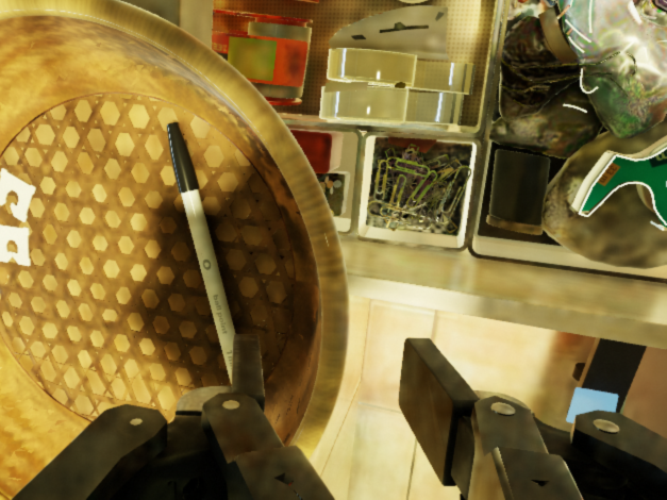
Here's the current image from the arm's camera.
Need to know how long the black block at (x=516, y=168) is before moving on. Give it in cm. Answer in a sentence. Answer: The estimated length of the black block at (x=516, y=168) is 5.0 cm.
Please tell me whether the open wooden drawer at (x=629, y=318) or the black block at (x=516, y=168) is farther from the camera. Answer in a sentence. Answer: Depth comparison of the open wooden drawer at (x=629, y=318) and the black block at (x=516, y=168): the farther is the black block.
